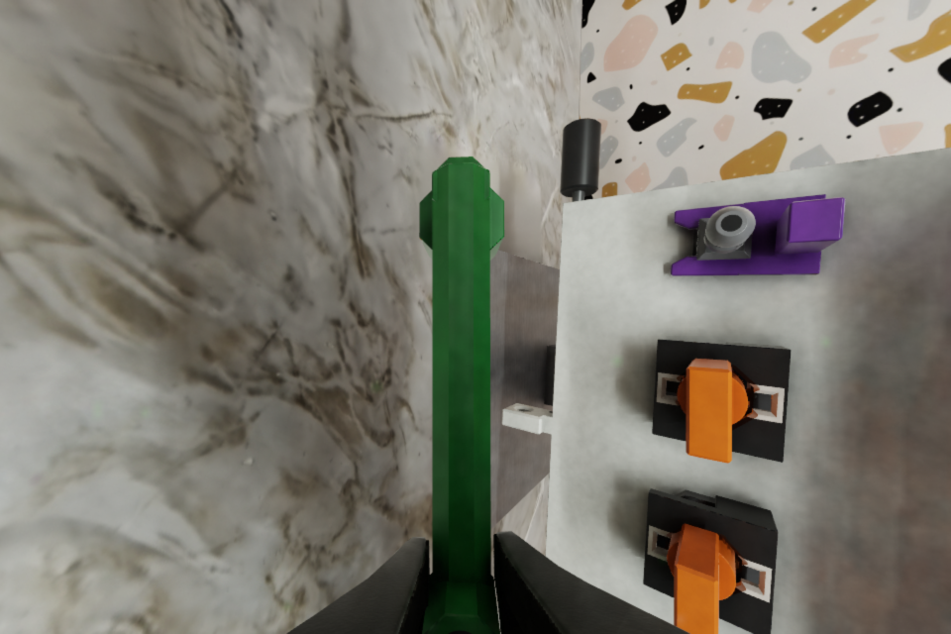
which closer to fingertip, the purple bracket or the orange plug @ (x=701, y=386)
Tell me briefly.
The answer is the orange plug.
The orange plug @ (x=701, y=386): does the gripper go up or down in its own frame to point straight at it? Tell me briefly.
Move up.
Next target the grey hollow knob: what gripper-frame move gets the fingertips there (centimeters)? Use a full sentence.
It needs 9.9 cm to the right, 9.1 cm up and 3.8 cm forward.
